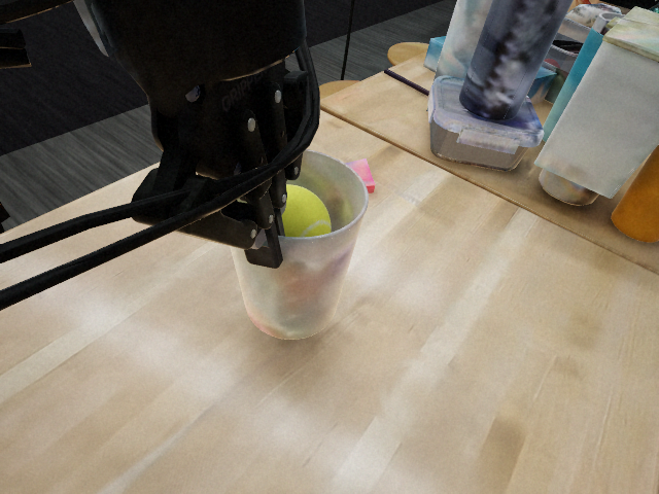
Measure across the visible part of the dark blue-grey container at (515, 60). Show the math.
Real size ≈ 8.9 cm
Edges: (480, 35), (541, 65)
Size in pixels = sqrt((541 - 480)^2 + (65 - 35)^2) = 68 px
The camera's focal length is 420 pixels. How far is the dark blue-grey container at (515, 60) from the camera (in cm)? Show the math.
Distance from the camera = focal length * real size / size in pixels = 420 * 8.9 / 68 = 55.0 cm
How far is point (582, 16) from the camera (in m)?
1.269
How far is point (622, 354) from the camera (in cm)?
41.1
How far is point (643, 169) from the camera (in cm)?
51.9
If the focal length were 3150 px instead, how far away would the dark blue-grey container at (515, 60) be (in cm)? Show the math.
Distance from the camera = focal length * real size / size in pixels = 3150 * 8.9 / 68 = 412.3 cm
